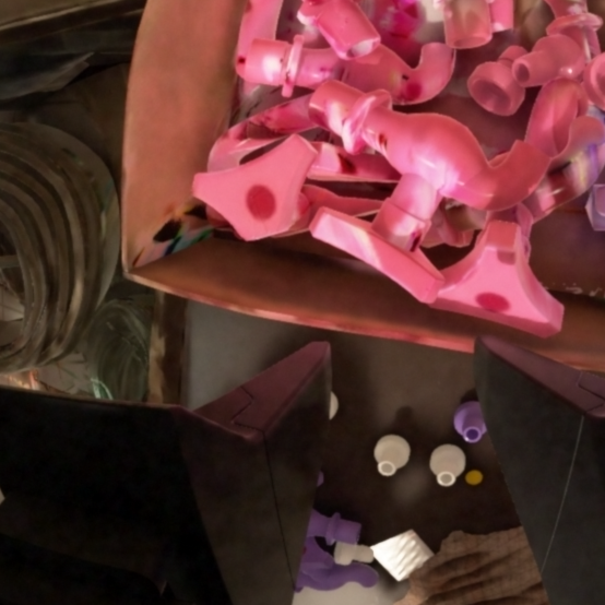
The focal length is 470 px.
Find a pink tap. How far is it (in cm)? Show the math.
Pixel: (443, 164)
Endpoints: (379, 269), (437, 113)
Size in pixels = √((437 - 379)² + (269 - 113)²) = 166 px
True size ≈ 5.8 cm
Distance from the camera = focal length · true size / size in pixels = 470 · 5.8 / 166 = 16.4 cm
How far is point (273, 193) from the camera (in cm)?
16.2
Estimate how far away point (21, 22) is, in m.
0.388
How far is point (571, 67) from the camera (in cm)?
17.0
